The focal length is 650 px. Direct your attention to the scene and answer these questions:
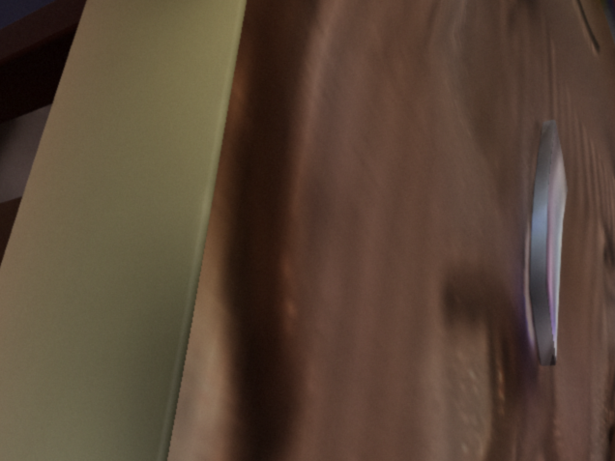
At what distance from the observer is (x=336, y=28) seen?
78 mm

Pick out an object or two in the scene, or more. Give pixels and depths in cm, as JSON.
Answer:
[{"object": "thin grey strip", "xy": [543, 303], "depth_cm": 11.6}]

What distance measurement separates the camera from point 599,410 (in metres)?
0.148

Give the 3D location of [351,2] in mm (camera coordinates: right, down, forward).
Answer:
(5, -28, 80)

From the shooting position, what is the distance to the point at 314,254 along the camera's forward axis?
66mm

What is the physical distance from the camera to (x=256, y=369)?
0.182 ft

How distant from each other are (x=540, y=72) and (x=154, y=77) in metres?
0.105

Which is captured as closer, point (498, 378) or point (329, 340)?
point (329, 340)

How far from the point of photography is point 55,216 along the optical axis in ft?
0.222

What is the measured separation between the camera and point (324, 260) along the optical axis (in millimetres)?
67

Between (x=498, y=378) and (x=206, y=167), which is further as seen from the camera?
(x=498, y=378)

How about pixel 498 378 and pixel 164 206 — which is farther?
pixel 498 378

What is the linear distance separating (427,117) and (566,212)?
7.5 cm

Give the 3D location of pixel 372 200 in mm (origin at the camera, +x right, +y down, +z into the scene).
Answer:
(8, -4, 76)

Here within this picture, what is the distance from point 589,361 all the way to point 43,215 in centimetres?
12.4

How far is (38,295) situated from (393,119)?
46mm

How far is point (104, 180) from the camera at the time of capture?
0.065 metres

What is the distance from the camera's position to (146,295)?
5.4 centimetres
